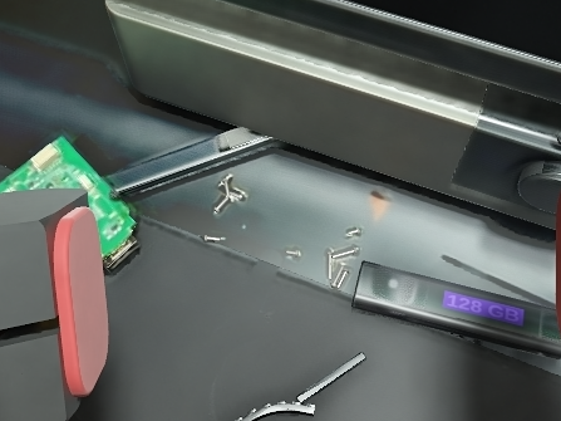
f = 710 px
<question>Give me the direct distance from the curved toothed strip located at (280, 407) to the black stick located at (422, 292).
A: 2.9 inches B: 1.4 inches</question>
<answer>A</answer>
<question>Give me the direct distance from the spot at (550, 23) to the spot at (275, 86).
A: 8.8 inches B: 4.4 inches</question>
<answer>B</answer>
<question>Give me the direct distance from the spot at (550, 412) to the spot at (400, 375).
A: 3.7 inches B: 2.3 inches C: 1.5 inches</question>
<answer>B</answer>
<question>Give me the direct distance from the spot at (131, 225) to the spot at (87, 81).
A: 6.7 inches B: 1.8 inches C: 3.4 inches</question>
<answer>C</answer>
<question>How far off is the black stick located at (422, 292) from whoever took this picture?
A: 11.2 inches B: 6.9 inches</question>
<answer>A</answer>
